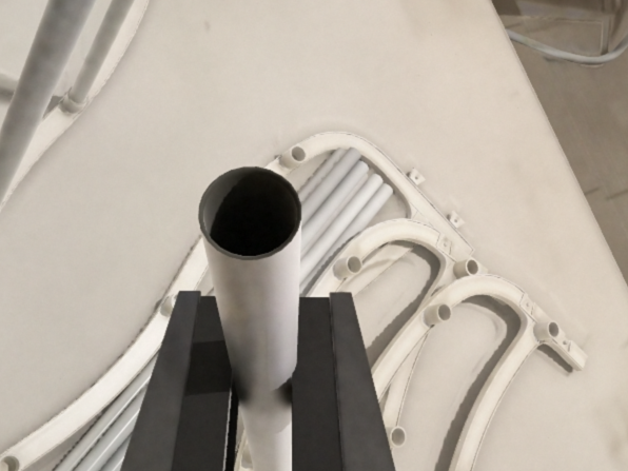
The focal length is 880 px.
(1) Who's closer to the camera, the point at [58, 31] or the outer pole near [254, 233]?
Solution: The outer pole near [254, 233] is closer to the camera.
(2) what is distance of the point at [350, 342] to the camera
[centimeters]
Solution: Its depth is about 16.1 cm.
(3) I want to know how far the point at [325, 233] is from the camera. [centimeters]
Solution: Roughly 67.4 cm.
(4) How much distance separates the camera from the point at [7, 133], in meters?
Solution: 0.314 m.
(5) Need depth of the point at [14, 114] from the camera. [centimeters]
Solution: About 30.0 cm.
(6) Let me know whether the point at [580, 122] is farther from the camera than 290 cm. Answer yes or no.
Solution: no
